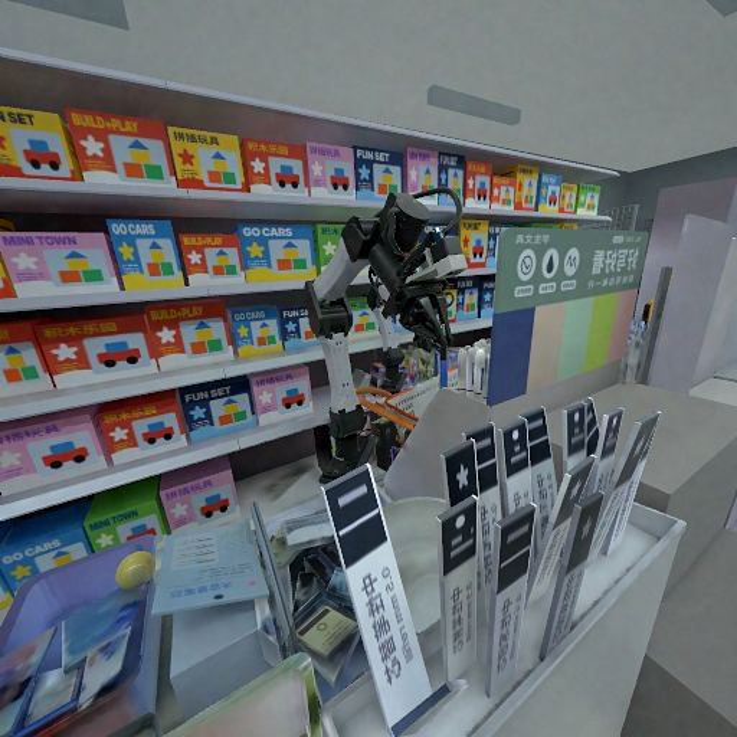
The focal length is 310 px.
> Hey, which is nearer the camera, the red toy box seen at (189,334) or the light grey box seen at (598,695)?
the light grey box
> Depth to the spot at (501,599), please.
141 millimeters
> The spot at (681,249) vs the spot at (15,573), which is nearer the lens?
the spot at (681,249)
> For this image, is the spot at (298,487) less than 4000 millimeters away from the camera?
yes
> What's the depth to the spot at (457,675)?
169 millimeters
